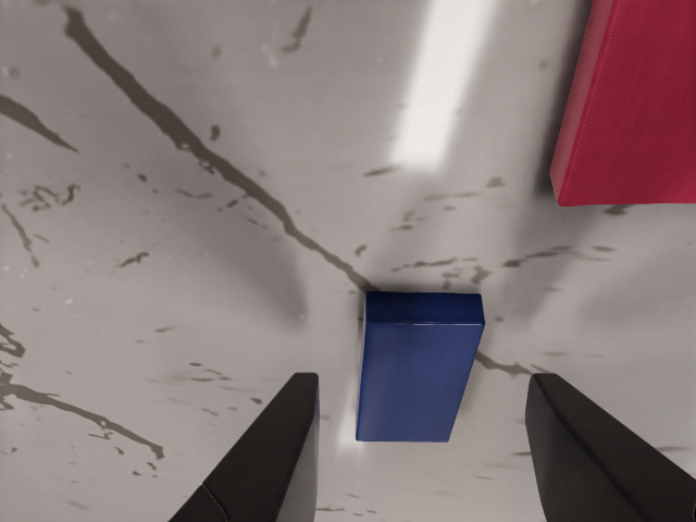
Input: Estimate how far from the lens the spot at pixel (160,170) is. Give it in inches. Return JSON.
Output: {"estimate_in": 3.9}
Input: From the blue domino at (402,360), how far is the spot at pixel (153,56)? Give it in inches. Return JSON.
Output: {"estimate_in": 2.6}
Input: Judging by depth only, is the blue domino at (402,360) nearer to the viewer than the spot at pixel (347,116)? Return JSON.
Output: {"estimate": false}
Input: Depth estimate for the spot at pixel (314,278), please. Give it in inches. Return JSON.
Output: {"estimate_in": 4.6}
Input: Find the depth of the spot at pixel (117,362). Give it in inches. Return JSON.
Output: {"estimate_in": 5.4}
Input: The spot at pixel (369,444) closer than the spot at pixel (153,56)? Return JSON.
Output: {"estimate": false}
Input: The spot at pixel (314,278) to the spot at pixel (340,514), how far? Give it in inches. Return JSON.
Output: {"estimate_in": 4.1}
